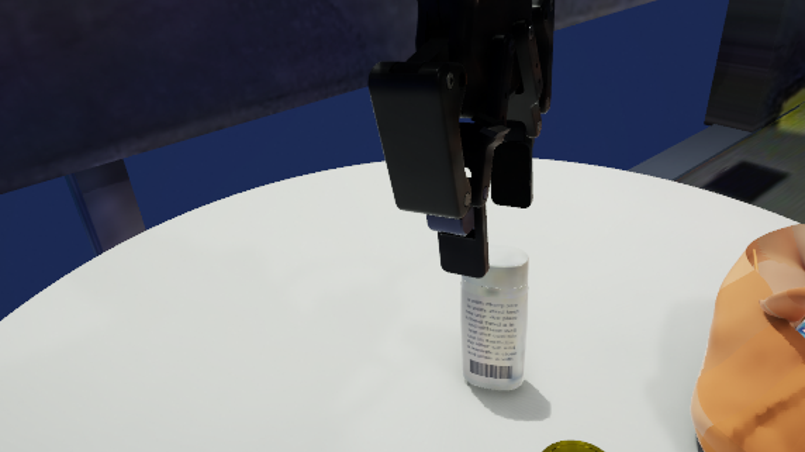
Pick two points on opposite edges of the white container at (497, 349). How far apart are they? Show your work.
Real size ≈ 4.9 cm
Edges: (460, 333), (526, 336)
Size in the image = √((526 - 460)² + (336 - 333)²) = 66 px
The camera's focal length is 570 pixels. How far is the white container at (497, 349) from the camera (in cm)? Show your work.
Distance = focal length · real size / size in the image = 570 · 4.9 / 66 = 42.3 cm
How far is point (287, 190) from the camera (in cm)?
78.4
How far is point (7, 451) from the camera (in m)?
0.422
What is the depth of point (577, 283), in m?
0.561
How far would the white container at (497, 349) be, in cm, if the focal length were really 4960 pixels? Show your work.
Distance = focal length · real size / size in the image = 4960 · 4.9 / 66 = 368.2 cm
